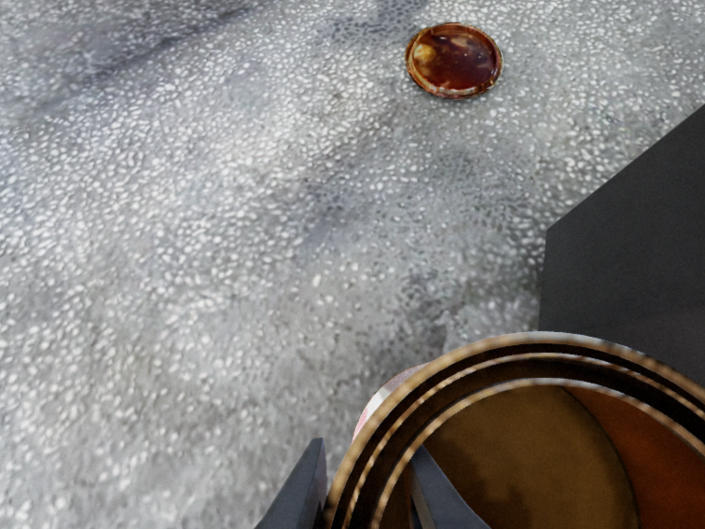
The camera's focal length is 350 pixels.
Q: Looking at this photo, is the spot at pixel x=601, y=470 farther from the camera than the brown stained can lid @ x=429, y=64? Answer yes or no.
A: no
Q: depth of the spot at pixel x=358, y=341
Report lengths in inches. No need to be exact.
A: 12 inches
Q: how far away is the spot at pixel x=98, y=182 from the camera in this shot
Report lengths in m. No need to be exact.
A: 0.35 metres
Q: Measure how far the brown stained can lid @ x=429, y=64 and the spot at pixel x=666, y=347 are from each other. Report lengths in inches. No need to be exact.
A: 14 inches
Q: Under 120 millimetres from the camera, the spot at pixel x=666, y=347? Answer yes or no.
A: no
